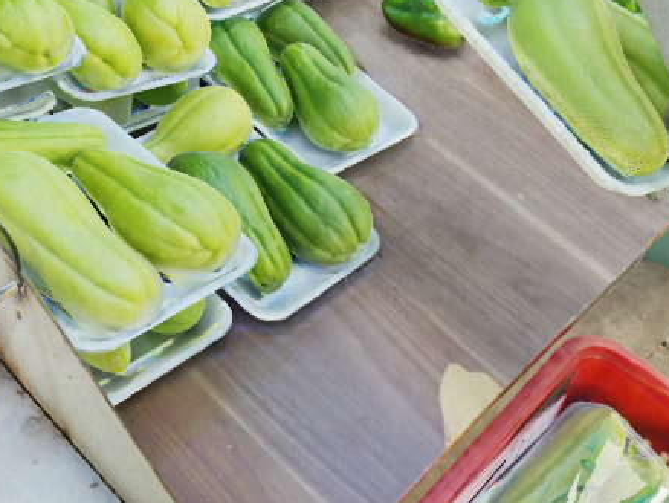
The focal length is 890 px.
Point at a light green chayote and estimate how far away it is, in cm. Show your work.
Location: (556, 16)
Opposite edges: (545, 98), (625, 59)
Apparent size = sqrt((625 - 545)**2 + (98 - 59)**2) = 89 px
Physical size ~ 5.0 cm
Depth = focal length * physical size / apparent size = 890 * 5.0 / 89 = 50.0 cm
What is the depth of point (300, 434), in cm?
60.1
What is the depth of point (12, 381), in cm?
57.4
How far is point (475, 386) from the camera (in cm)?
66.2
